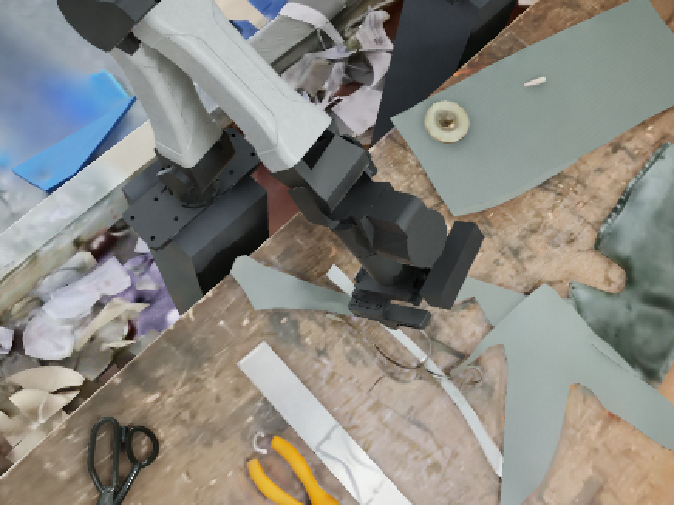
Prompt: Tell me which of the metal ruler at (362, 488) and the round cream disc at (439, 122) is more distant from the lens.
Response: the round cream disc

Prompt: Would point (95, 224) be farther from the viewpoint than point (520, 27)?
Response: yes

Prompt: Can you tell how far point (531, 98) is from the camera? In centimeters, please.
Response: 112.4 cm

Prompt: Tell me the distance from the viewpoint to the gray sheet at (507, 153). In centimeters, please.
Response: 109.1 cm

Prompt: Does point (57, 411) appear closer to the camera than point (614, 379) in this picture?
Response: no

